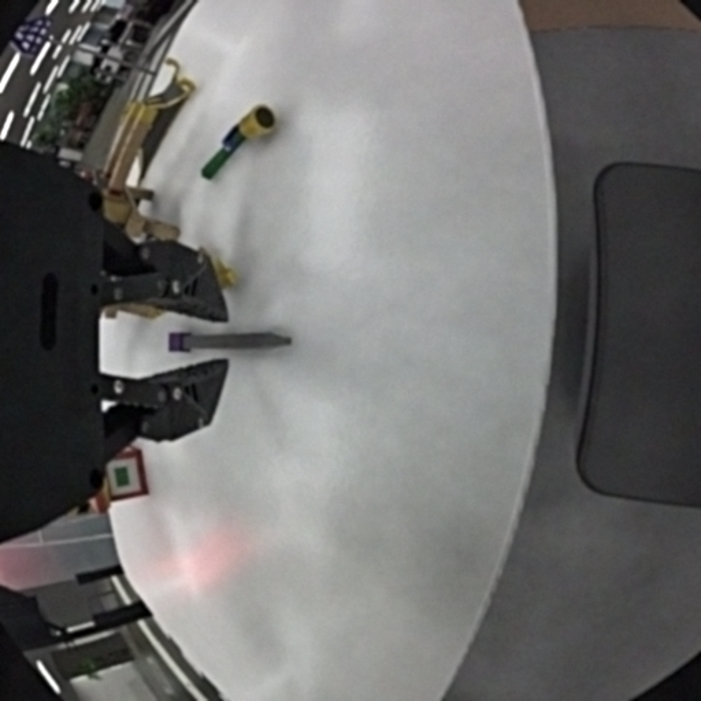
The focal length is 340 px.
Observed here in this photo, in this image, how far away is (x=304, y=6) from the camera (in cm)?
19.4

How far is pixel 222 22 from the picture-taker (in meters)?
0.29

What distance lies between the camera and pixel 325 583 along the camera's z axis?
0.551 ft

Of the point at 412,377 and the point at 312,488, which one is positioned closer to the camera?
the point at 412,377

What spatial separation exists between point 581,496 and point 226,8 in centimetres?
123.8

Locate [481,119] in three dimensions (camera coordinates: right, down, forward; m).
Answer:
(0.057, -0.101, 0.120)

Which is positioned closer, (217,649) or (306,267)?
(306,267)

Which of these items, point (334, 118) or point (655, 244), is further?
point (655, 244)

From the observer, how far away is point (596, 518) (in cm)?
66.3

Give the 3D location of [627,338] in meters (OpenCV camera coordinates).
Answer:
(0.432, -0.018, 0.413)

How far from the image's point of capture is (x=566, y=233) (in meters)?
0.73

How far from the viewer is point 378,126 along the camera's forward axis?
151 mm

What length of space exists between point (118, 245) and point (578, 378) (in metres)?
0.91

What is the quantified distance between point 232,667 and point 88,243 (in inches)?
16.77

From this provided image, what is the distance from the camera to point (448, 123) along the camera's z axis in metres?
0.13

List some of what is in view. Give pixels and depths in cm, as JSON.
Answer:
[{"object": "green bar", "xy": [206, 173], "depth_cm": 23.4}]

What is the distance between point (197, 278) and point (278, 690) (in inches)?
14.02

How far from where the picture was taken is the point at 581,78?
0.64 m
